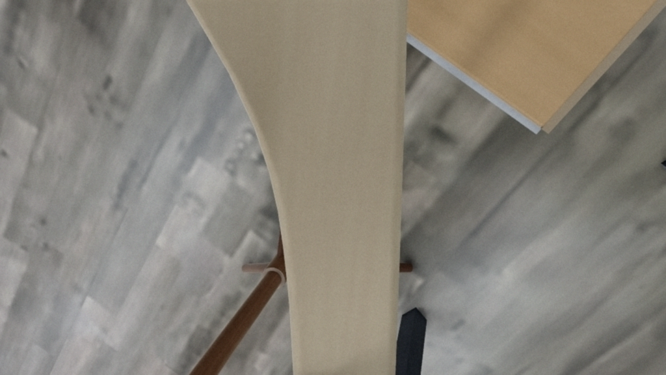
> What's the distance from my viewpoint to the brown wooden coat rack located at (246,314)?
28.9 in
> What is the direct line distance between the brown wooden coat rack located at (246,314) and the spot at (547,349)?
28.2 in
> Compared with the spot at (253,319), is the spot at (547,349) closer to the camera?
nope
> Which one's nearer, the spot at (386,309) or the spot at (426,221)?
the spot at (386,309)
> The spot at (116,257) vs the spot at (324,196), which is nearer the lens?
the spot at (324,196)
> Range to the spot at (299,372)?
3.1 in
